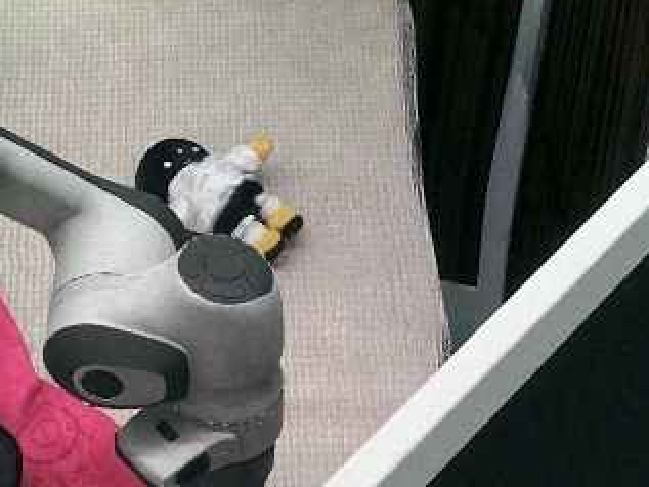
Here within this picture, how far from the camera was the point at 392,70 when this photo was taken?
8.202 feet

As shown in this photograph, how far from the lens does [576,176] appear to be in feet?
8.58

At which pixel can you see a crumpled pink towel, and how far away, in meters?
(23, 467), 2.070 meters

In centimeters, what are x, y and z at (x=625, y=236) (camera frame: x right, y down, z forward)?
(10.7, -0.3, 82.2)

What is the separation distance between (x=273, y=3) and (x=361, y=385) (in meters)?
0.58

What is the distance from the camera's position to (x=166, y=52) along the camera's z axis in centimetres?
251.7

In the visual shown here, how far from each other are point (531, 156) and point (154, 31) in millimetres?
538

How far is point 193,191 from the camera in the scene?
2273 mm

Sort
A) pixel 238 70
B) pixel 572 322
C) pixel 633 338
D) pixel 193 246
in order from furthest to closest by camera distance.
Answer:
pixel 238 70 → pixel 193 246 → pixel 633 338 → pixel 572 322

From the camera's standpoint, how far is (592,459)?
3.040 ft

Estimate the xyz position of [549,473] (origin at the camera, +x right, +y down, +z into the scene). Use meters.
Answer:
(0.087, 0.089, 0.887)

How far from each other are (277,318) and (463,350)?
36.84 inches

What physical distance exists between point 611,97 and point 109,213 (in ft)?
2.76

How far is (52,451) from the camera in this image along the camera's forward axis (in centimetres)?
207.6

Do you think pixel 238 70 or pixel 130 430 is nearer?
pixel 130 430

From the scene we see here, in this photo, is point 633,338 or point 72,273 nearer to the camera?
point 633,338

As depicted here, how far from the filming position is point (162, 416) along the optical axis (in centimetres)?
177.4

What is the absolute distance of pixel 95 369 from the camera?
1697 millimetres
